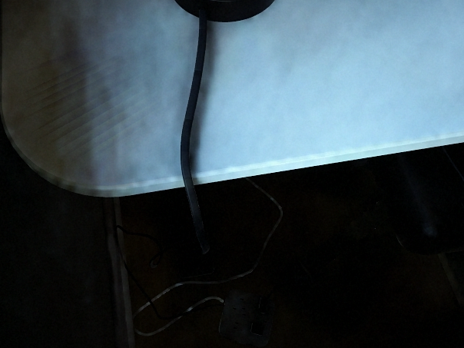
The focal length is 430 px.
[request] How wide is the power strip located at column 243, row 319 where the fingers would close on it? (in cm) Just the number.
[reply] 10.5
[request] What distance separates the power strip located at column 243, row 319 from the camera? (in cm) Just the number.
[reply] 90.8
